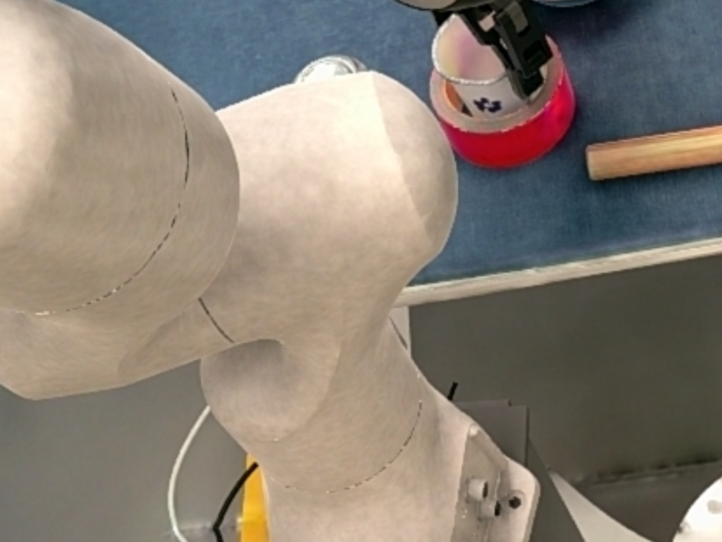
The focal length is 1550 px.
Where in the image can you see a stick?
(626,158)

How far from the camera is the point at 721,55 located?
113.3 cm

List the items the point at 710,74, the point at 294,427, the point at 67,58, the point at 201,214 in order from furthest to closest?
the point at 710,74, the point at 294,427, the point at 201,214, the point at 67,58

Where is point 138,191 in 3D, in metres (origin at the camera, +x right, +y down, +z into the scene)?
(-0.075, -0.027, 0.526)

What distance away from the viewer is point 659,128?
111.7cm

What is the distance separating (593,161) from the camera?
1.094m

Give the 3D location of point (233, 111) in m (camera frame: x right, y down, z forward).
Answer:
(-0.060, -0.075, 0.734)

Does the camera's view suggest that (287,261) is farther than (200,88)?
No

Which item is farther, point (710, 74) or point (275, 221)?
point (710, 74)

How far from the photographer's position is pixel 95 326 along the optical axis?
0.619 metres

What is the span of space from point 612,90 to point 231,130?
498 millimetres

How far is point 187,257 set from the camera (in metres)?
0.593

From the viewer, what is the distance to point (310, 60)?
1257 millimetres

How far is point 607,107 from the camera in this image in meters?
1.141

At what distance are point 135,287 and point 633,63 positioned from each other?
66.7 cm

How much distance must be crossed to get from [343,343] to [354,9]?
1.851ft

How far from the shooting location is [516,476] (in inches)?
39.45

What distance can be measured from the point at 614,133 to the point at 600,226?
3.11 inches
